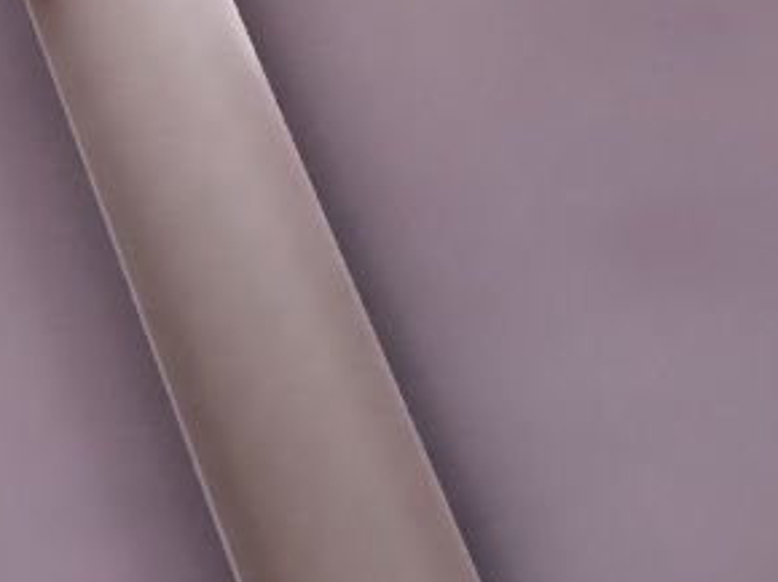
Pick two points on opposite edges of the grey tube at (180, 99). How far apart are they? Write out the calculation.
Actual size: about 2.5 cm
Endpoints: (75, 138), (262, 70)
Size in pixels = sqrt((262 - 75)^2 + (138 - 70)^2) = 199 px
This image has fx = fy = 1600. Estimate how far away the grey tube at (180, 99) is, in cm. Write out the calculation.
Distance = focal length * actual size / size in pixels = 1600 * 2.5 / 199 = 20.1 cm
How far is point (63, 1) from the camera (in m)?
0.203
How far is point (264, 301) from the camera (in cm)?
18.3
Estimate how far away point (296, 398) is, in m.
0.179
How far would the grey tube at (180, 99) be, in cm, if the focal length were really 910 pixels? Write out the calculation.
Distance = focal length * actual size / size in pixels = 910 * 2.5 / 199 = 11.4 cm
